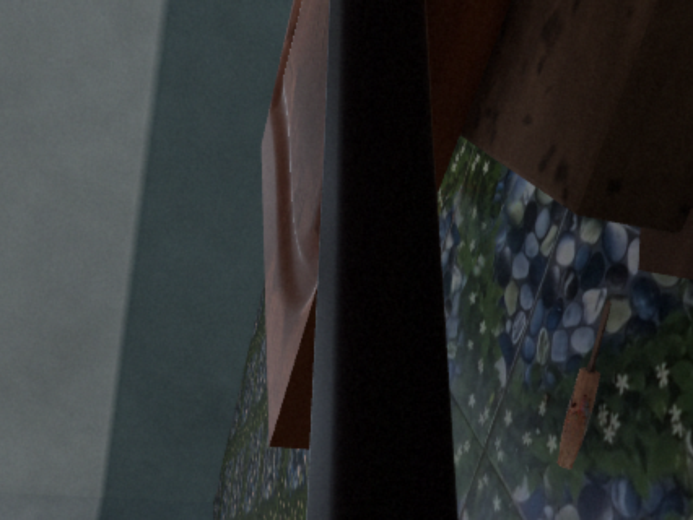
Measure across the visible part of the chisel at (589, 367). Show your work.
True span ≈ 19.5 cm
Edge pixels: (565, 467), (607, 300)
Apparent span = √((607 − 565)² + (467 − 300)²) = 172 px
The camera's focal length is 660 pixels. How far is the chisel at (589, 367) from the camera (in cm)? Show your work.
Distance from the camera = focal length × true span ÷ apparent span = 660 × 19.5 ÷ 172 = 74.8 cm
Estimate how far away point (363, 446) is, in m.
0.076
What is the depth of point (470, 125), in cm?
13.4
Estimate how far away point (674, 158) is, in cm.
9.4
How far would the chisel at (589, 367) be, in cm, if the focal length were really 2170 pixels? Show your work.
Distance from the camera = focal length × true span ÷ apparent span = 2170 × 19.5 ÷ 172 = 246.0 cm
